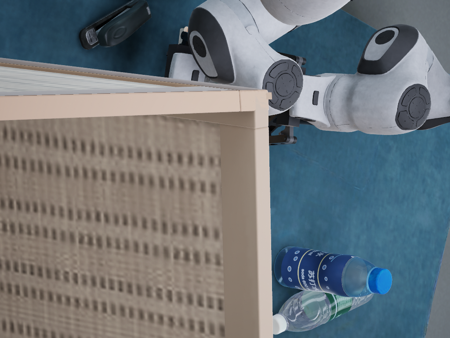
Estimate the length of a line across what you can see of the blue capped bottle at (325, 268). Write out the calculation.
Physical span ≈ 6.5 cm
Edges: (322, 292), (328, 252)
Span in the image = √((328 − 322)² + (292 − 252)²) = 40 px
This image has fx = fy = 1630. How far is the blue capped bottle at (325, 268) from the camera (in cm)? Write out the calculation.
Distance from the camera = focal length × physical span / span in the image = 1630 × 6.5 / 40 = 264.9 cm
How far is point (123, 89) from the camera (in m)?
1.084
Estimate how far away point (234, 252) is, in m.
1.173
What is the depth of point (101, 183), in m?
1.277
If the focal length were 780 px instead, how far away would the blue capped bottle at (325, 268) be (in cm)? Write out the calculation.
Distance from the camera = focal length × physical span / span in the image = 780 × 6.5 / 40 = 126.8 cm
